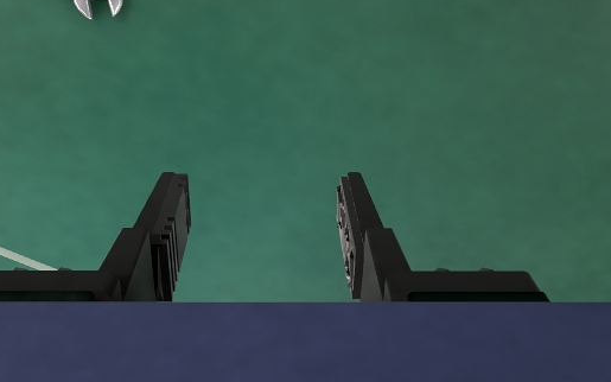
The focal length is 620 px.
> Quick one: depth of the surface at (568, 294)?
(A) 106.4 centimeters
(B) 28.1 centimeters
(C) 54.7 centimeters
B
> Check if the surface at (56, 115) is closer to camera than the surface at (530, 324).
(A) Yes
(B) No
B
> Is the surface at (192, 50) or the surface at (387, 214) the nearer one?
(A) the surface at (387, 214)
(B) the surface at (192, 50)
B
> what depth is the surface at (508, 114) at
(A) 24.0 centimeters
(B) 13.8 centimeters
A
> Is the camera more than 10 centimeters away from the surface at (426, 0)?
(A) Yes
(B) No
A
